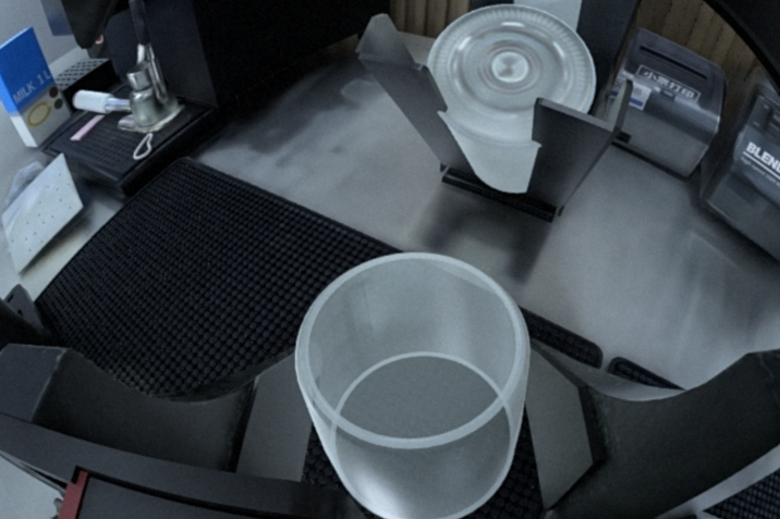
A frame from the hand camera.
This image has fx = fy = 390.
The camera is separated from the black drip tray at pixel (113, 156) by 34.2 cm.
The camera is separated from the black cup holder at pixel (609, 7) by 17.2 cm.
The camera is separated from the portafilter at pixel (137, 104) by 33.4 cm.
The lateral shift required before the jaws line up with the portafilter is 31.8 cm to the left.
Aligning the TCP with the black drip tray requires a shift to the left.
